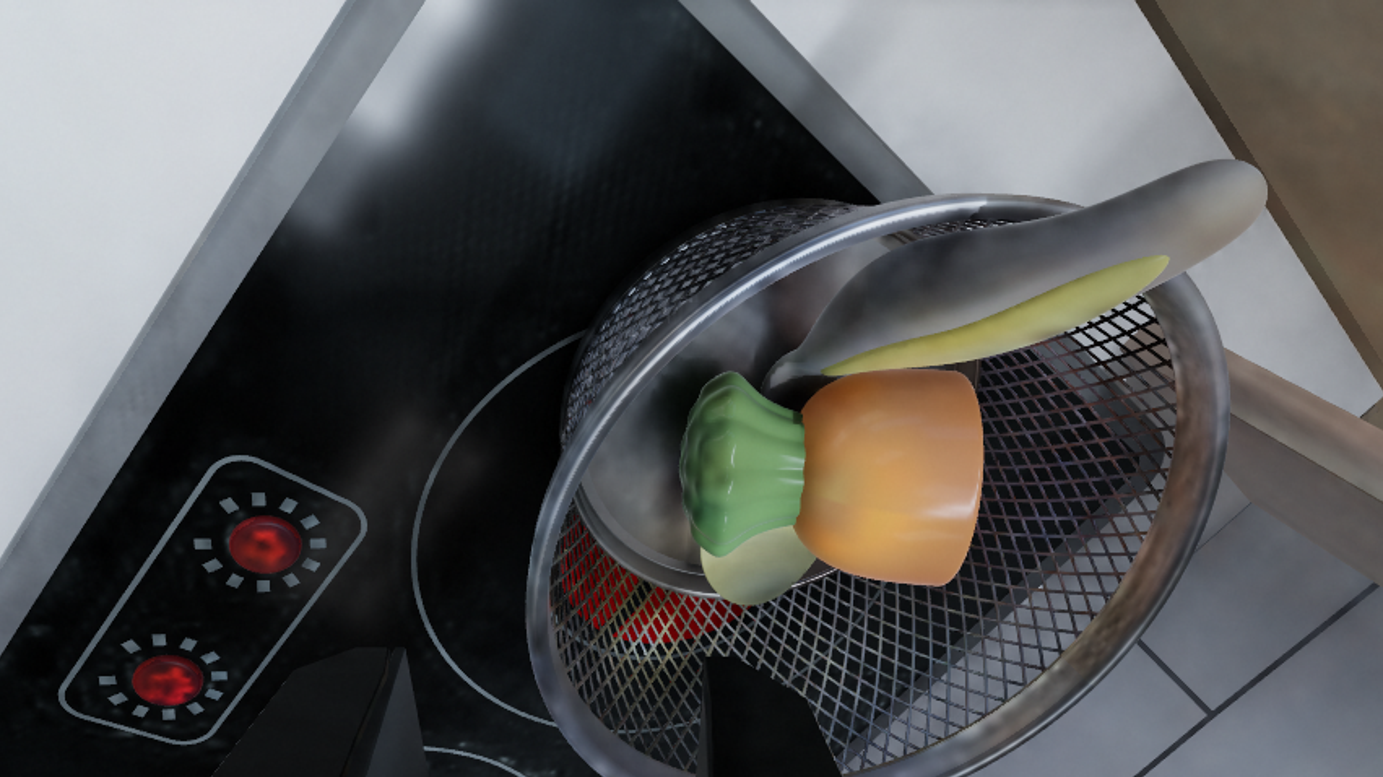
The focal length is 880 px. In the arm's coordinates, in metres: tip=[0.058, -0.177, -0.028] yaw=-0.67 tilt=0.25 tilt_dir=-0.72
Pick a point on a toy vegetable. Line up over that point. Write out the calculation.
Toy vegetable: pixel (920, 477)
Where the gripper would land: (539, 644)
Error right in the picture ≈ 0.061 m
Error up in the picture ≈ 0.010 m
Picture right, in the arm's axes = (cos(yaw), sin(yaw)) = (cos(-0.67), sin(-0.67)) = (0.784, -0.621)
Picture up, in the arm's axes = (-sin(yaw), cos(yaw)) = (0.621, 0.784)
Move = error right × picture right + error up × picture up = 0.061 × (0.784, -0.621) + 0.010 × (0.621, 0.784) = (0.054, -0.030) m
New position = tip + move = (0.058, -0.177) + (0.054, -0.030) = (0.112, -0.207) m
Length of the move = √(0.054² + (-0.030)²) = 0.062 m
Already lined up (within 0.02 m)? 0.062 ≥ 0.02, so no
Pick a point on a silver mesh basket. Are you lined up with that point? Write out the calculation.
Silver mesh basket: pixel (654, 371)
Where the gripper would land: (539, 644)
Error right in the picture ≈ 0.016 m
Error up in the picture ≈ 0.038 m
Picture right, in the arm's axes = (cos(yaw), sin(yaw)) = (cos(-0.67), sin(-0.67)) = (0.784, -0.621)
Picture up, in the arm's axes = (-sin(yaw), cos(yaw)) = (0.621, 0.784)
Move = error right × picture right + error up × picture up = 0.016 × (0.784, -0.621) + 0.038 × (0.621, 0.784) = (0.036, 0.020) m
New position = tip + move = (0.058, -0.177) + (0.036, 0.020) = (0.094, -0.157) m
Length of the move = √(0.036² + 0.020²) = 0.041 m
Lined up (within 0.02 m)? 0.041 ≥ 0.02, so no
